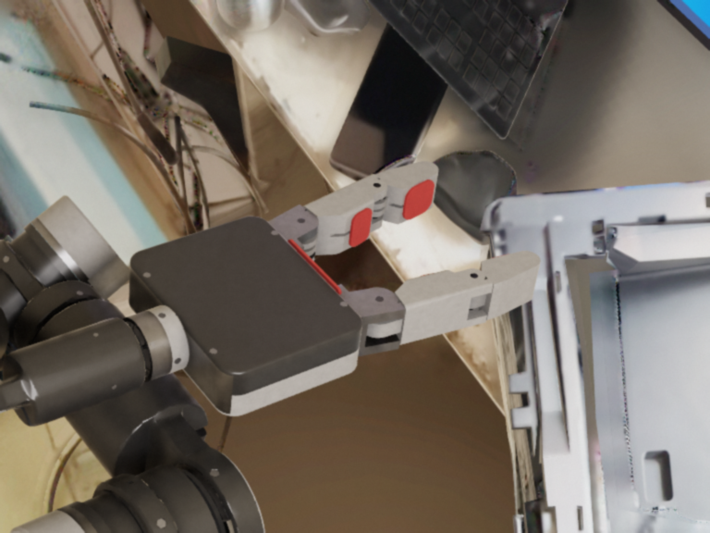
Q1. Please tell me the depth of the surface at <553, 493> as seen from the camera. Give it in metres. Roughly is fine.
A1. 1.4

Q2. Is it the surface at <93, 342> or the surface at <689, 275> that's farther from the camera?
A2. surface at <689, 275>

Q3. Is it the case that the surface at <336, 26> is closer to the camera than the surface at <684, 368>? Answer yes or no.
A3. no

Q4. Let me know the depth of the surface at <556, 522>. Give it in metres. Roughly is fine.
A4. 1.4

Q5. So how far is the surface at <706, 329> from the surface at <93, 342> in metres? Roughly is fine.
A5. 0.6

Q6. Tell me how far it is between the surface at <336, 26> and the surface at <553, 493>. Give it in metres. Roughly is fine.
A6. 0.5

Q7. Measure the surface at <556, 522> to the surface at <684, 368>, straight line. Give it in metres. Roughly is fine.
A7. 0.2

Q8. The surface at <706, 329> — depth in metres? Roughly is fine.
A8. 1.5

